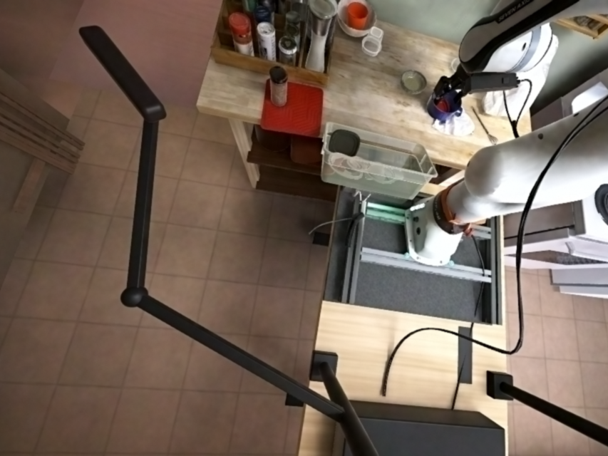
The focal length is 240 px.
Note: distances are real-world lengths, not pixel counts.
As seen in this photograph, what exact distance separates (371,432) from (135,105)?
32.05 inches

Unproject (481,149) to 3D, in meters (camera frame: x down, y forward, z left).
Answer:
(-0.145, 0.406, -0.332)

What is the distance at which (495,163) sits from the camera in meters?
0.371

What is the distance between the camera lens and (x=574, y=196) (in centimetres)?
38.7

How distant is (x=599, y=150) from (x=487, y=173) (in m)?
0.129

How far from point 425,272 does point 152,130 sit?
0.789m

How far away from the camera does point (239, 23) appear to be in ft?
2.210

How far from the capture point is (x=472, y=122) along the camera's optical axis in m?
0.800

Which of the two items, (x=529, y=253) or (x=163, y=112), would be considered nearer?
(x=163, y=112)

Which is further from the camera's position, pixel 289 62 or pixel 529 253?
pixel 529 253

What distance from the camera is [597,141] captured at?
0.279 meters

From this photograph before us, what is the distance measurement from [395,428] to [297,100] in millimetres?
965

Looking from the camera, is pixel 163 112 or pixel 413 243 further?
pixel 413 243

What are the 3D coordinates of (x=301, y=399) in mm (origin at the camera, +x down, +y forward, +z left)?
(282, 396, 0)

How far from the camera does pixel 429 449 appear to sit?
560 mm

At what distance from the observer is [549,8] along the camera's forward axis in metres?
0.345

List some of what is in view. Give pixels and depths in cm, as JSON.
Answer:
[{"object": "clear plastic bin", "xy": [400, 170], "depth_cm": 64.3}, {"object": "white napkin", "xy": [455, 125], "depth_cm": 79.9}, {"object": "small dish", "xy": [419, 82], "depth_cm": 82.5}, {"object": "small black lid", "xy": [348, 145], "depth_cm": 78.2}, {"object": "red silicone mat", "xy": [295, 121], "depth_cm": 76.2}, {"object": "clear plastic container", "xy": [375, 33], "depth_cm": 79.1}]

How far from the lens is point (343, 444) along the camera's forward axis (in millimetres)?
560
